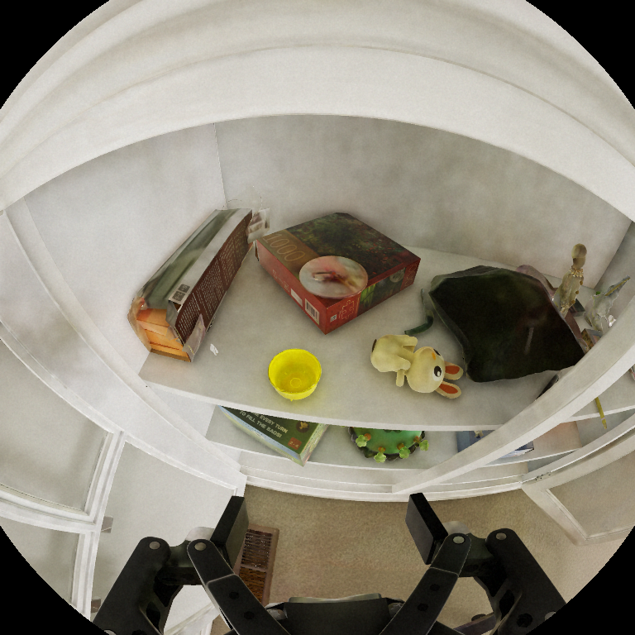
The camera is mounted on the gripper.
### Who is nearer to the camera, the spot at (498, 504) or the cream toy rabbit located at (421, 374)?
The cream toy rabbit located at (421, 374).

### Who is nearer to the camera, the spot at (594, 292) or the yellow bowl located at (289, 368)?
The yellow bowl located at (289, 368).

### Who is nearer to the camera, the large black slab located at (496, 327) or the spot at (391, 472)?
The large black slab located at (496, 327).

### Who is nearer to the camera, the spot at (460, 482) or the spot at (147, 337)?
The spot at (147, 337).

### What's the camera's distance to the spot at (255, 574)?
Approx. 21.5 inches.

### Give the depth of the spot at (260, 457) relative to the camera.
Approx. 29.6 inches.

### Estimate, in the real 3D scene, the distance from the yellow bowl located at (289, 368) to the large black slab located at (496, 327).
Approx. 10.8 inches.

